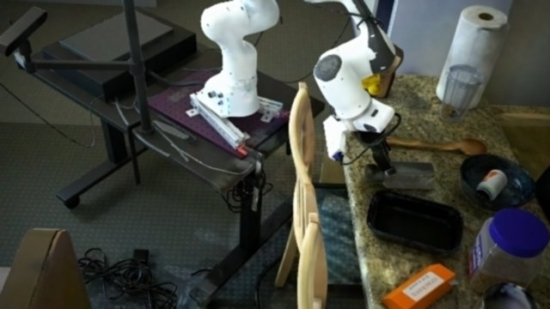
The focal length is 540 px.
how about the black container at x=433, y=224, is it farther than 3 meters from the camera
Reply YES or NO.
NO
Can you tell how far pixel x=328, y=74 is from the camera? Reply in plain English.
About 1.16 meters from the camera.
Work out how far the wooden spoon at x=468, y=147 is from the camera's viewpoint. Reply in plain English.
Looks like 1.53 meters.
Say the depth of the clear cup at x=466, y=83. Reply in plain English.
That's 1.50 meters.
